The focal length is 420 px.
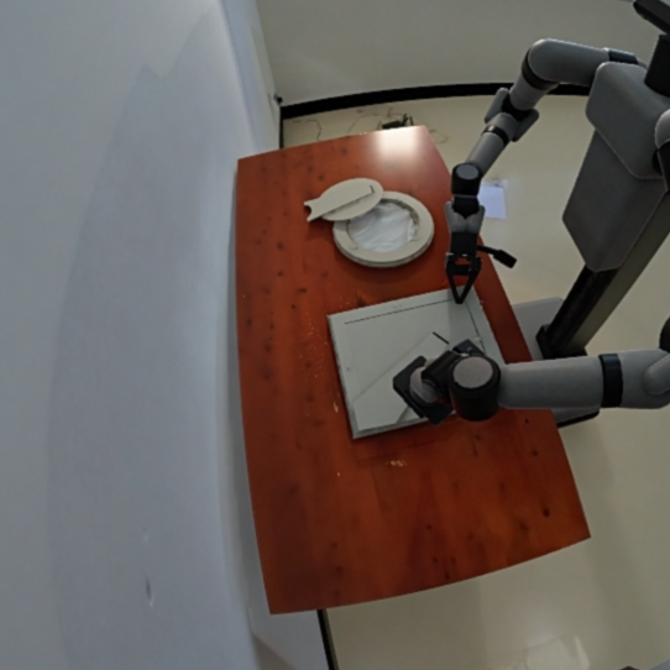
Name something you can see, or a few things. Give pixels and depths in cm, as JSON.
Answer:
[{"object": "beige round backing board", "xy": [335, 202], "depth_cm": 101.4}]

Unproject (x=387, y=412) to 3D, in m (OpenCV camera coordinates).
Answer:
(0.093, 0.139, 0.743)

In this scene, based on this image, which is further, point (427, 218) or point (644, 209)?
point (427, 218)

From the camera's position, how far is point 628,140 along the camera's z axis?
491mm

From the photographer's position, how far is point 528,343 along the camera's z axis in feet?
4.49

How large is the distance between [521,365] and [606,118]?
1.528ft

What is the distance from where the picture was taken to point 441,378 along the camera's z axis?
1.660ft

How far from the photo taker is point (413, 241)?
926 mm

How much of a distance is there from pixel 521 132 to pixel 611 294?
47.3 centimetres

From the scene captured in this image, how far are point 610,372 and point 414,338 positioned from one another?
451 millimetres

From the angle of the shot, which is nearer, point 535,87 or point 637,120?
point 637,120

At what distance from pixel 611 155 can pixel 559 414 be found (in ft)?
3.01

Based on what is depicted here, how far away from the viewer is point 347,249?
0.94m

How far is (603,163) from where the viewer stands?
2.012 feet

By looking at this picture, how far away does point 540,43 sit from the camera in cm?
56.1

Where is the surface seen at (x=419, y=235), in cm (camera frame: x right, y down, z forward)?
(19.1, -22.9, 93.3)

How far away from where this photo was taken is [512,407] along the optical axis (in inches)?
17.61

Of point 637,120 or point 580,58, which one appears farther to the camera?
point 580,58
